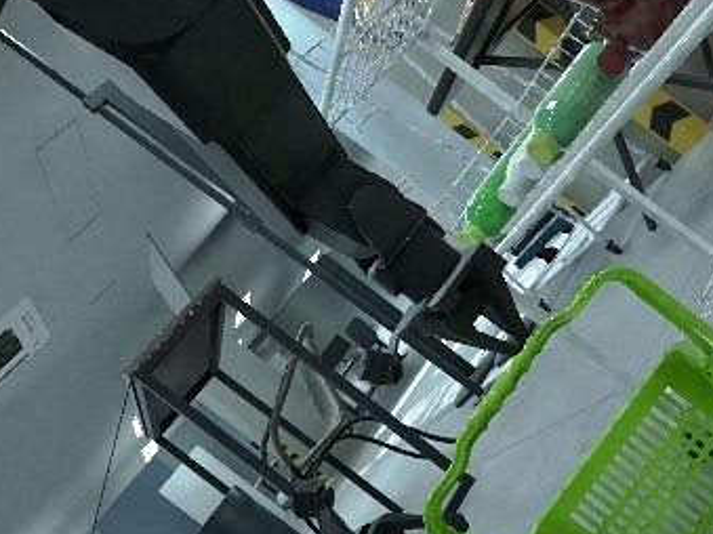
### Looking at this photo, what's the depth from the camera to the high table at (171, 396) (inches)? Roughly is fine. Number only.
75

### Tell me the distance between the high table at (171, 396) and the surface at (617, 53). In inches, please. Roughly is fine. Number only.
59

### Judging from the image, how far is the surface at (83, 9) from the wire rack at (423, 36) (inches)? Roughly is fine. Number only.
30

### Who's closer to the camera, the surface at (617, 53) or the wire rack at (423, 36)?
surface at (617, 53)

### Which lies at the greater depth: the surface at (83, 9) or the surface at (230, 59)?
surface at (230, 59)

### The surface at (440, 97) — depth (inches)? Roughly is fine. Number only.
78

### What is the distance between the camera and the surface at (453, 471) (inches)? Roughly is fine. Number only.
21

